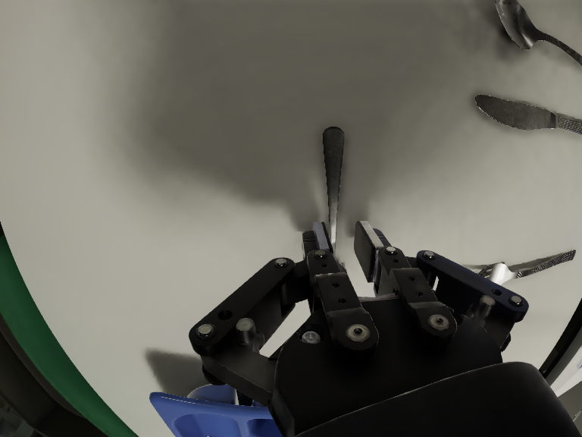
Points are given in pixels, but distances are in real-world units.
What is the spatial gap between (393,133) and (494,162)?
0.286 ft

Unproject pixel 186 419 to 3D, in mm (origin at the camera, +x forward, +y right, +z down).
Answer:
(248, -127, 245)

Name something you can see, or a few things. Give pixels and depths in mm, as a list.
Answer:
- silver spoon [516,19]: 110 mm
- silver knife [547,118]: 136 mm
- silver fork [500,276]: 191 mm

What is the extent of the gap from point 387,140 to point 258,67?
88mm

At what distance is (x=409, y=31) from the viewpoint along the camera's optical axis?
0.126 m

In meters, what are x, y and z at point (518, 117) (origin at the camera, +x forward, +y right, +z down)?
(0.138, 0.166, -0.073)

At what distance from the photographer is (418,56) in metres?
0.132

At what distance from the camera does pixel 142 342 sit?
222 millimetres

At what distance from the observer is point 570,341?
0.303 metres

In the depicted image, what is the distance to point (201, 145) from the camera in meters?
0.154

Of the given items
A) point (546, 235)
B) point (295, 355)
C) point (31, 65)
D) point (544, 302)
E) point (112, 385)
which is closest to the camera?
point (295, 355)

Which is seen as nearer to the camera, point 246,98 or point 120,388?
point 246,98

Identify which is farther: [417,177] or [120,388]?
[120,388]

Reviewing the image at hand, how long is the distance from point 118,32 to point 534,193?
339 millimetres

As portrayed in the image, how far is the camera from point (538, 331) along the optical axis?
237mm

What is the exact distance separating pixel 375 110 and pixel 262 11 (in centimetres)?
9.0

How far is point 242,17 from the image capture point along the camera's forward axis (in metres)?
0.125

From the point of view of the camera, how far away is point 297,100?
145 millimetres
